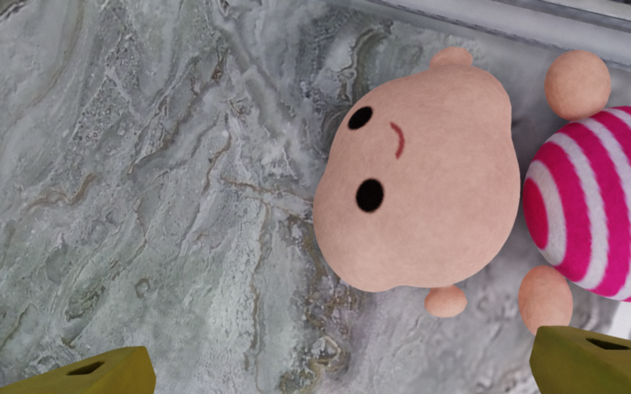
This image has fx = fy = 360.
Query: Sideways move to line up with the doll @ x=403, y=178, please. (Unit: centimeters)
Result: Right 2.5 centimeters.
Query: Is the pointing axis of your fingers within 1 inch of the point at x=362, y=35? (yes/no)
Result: No.
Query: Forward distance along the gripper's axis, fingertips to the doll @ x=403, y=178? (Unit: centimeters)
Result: 5.3 centimeters.
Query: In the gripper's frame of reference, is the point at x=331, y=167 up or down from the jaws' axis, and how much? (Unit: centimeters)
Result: Up 1.9 centimeters.
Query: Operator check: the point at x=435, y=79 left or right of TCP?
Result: Right.
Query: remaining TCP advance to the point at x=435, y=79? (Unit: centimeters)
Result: 7.8 centimeters.
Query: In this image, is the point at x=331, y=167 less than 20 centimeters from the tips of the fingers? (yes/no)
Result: Yes.
